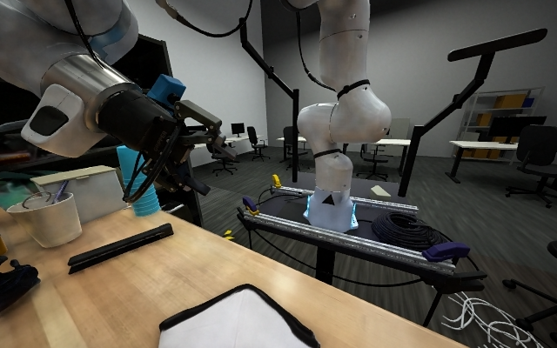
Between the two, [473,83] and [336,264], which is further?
[336,264]

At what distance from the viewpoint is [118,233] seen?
48.3 centimetres

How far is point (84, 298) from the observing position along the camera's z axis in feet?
1.01

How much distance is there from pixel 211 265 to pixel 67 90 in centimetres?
36.3

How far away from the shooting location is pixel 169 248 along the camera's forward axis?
0.42 meters

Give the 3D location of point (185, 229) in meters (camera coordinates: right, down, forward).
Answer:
(-0.278, 0.166, 0.496)

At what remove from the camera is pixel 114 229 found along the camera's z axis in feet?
1.65

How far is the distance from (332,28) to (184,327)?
61.6 cm

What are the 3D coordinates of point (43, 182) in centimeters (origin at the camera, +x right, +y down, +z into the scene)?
(-65.2, 2.3, 45.9)

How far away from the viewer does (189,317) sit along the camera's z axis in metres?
0.26

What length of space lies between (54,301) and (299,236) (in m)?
0.54

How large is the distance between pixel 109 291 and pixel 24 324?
103 millimetres

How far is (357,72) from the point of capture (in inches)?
14.84

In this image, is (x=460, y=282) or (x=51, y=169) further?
(x=51, y=169)

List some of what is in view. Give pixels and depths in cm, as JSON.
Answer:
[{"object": "off-white block", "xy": [382, 194], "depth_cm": 69.0}, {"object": "lidded tub", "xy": [90, 193], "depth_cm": 53.4}, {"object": "black stapler", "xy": [97, 253], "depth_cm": 38.0}, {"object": "whitish plastic cup", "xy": [50, 217], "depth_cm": 41.1}, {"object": "crumpled dark fabric", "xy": [28, 277], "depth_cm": 31.0}]

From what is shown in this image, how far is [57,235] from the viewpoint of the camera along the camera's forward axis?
43.1cm

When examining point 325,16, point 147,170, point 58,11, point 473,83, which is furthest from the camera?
point 473,83

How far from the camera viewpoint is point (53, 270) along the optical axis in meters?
0.37
